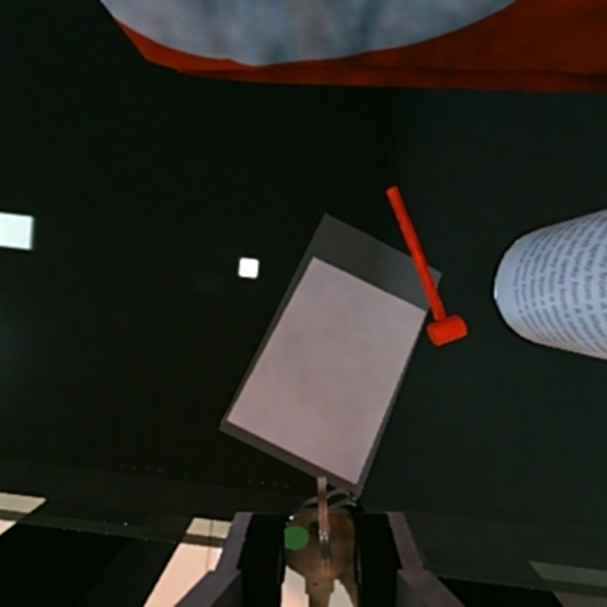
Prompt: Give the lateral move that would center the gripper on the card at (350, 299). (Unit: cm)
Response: 1.3 centimeters right.

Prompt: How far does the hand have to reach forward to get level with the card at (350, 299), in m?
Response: ~0.041 meters.

